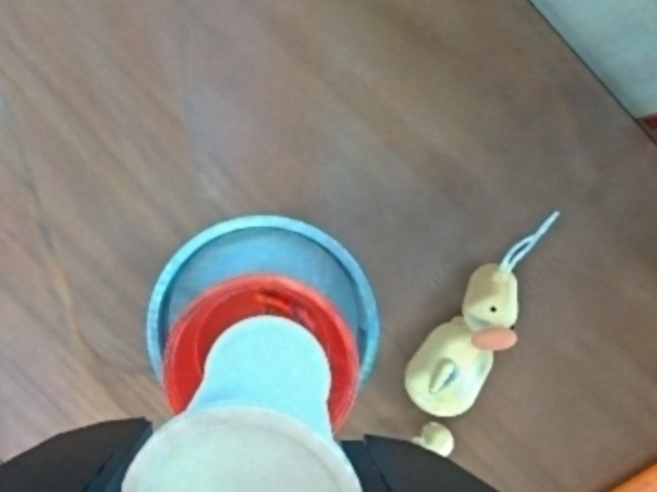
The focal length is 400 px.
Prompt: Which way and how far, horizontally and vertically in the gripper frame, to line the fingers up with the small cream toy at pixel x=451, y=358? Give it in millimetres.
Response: Right: 79mm and down: 15mm.

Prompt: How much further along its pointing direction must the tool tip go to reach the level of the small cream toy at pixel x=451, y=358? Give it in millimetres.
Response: 105mm.

